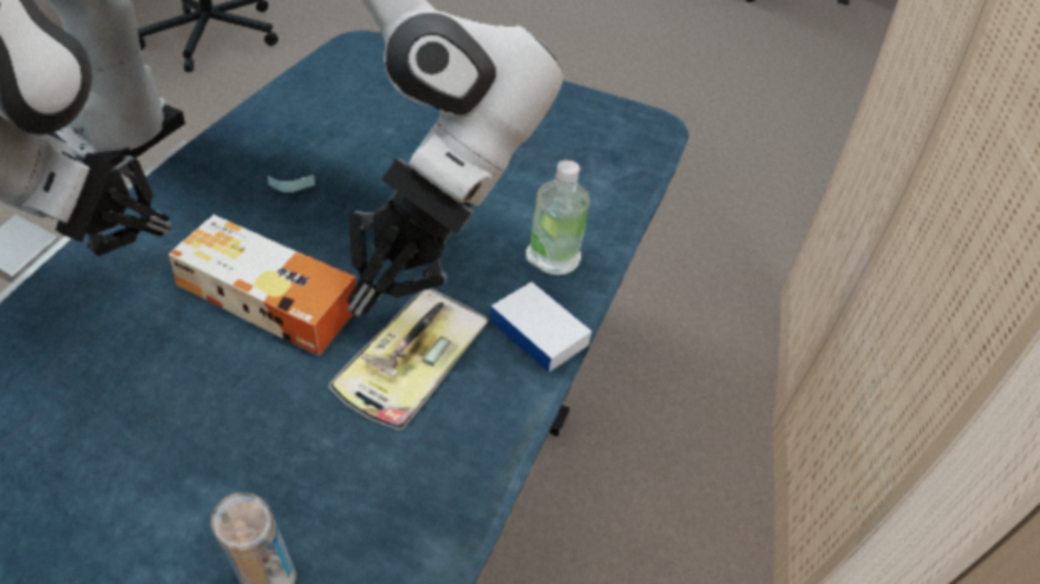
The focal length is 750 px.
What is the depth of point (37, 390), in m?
0.721
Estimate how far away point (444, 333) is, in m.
0.854
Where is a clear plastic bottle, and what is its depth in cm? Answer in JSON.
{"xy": [553, 251], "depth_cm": 91.9}
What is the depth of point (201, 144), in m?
1.091
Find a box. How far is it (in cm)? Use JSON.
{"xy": [268, 283], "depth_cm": 81.8}
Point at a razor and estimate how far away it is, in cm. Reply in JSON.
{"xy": [387, 373], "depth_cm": 79.2}
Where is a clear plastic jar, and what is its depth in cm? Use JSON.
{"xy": [272, 569], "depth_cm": 56.0}
